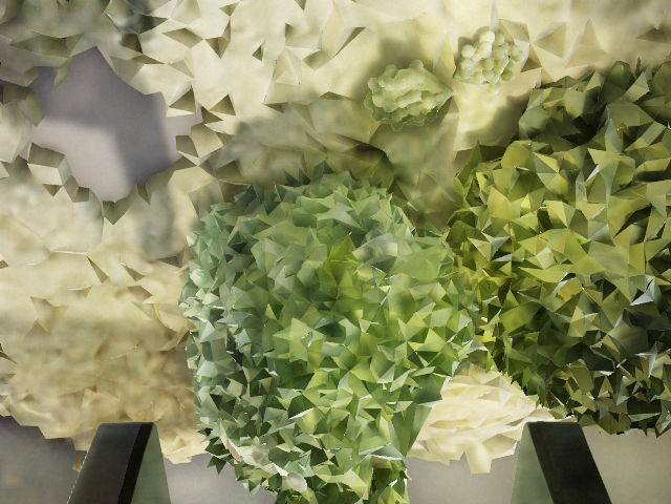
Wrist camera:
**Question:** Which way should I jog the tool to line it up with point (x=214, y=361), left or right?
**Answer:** left

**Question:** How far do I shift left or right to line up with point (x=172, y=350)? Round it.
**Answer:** 3 centimeters to the left

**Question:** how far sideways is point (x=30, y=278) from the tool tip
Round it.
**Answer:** 5 centimeters to the left

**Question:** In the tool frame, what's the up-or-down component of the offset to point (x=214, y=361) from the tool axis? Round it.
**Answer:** 1 centimeter up

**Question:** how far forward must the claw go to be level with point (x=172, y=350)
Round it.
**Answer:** 3 centimeters

